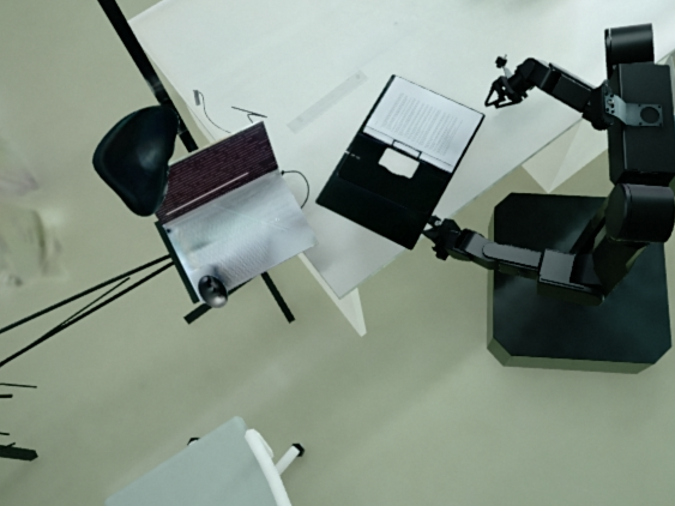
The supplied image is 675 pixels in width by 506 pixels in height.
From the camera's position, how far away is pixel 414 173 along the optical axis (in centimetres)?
219.0

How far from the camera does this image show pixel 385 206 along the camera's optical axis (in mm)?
2162

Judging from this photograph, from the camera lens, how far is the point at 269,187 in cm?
206.1

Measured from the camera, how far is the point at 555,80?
2003 mm

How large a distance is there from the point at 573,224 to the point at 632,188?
3.844 feet

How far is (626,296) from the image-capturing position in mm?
2515

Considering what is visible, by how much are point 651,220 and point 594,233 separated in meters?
0.801

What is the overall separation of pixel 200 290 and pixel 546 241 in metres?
1.288

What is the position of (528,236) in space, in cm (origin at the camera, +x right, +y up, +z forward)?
(68.6, 5.8, 261.4)

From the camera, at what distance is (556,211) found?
2.636 metres

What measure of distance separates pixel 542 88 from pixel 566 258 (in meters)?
0.510

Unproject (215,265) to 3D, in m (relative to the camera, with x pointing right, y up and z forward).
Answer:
(-0.327, -0.033, 2.002)

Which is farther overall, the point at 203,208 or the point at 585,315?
the point at 585,315

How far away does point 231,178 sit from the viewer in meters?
1.990

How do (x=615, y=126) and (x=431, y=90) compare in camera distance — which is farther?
(x=431, y=90)

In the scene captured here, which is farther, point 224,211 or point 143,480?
point 143,480

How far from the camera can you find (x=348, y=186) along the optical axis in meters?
2.193
